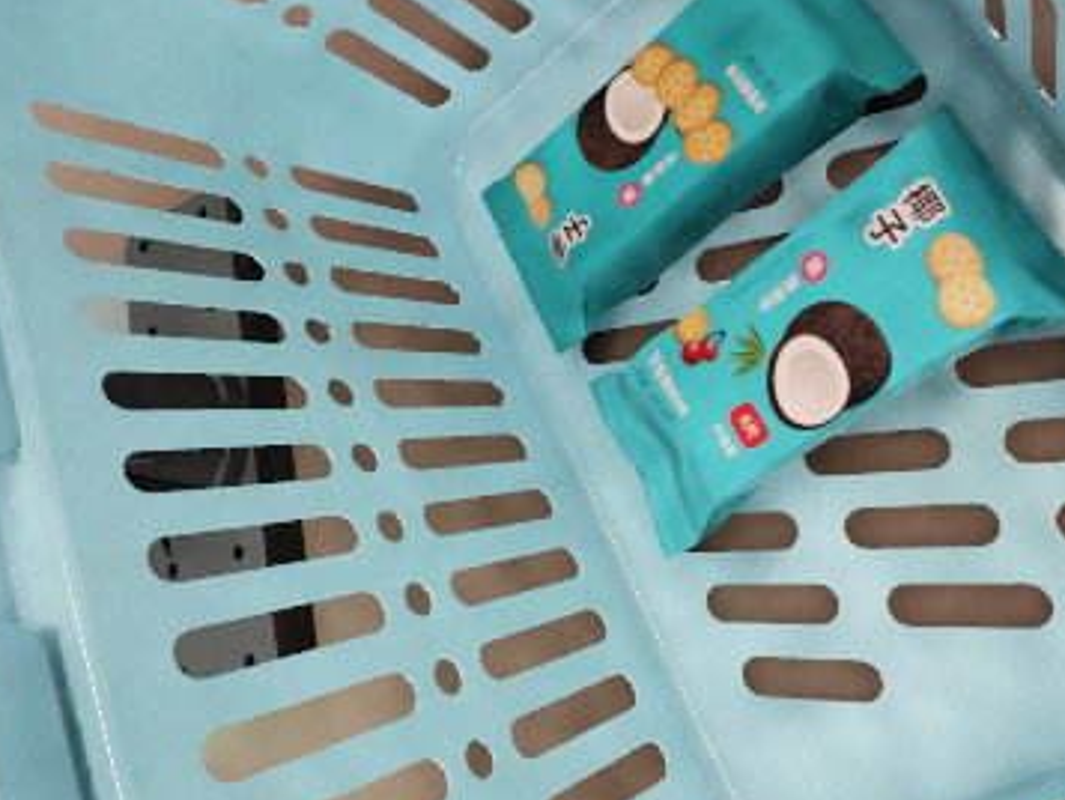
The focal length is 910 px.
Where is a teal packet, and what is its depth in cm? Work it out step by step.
Location: (672, 129)
Edges: (626, 65), (739, 208)
Apparent span = sqrt((739 - 626)^2 + (208 - 65)^2) = 182 px
Actual span: about 5.2 cm
Depth = focal length * actual span / apparent span = 910 * 5.2 / 182 = 26.0 cm
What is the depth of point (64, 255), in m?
0.20
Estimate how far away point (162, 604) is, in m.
0.17
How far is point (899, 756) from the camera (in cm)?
23.5
